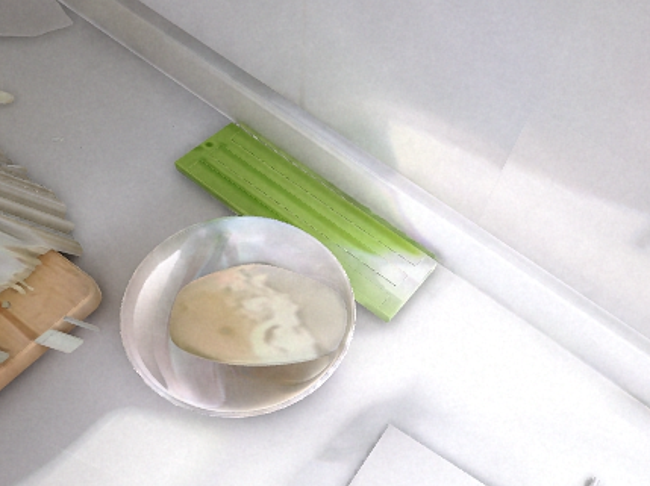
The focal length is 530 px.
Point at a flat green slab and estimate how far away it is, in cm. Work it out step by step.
Location: (249, 179)
Opposite edges: (204, 142), (413, 293)
Size in pixels = √((413 - 204)² + (293 - 142)²) = 258 px
True size ≈ 24.5 cm
Depth = focal length · true size / size in pixels = 530 · 24.5 / 258 = 50.3 cm
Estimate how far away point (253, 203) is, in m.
0.476
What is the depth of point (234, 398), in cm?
38.0
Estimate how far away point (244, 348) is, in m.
0.356
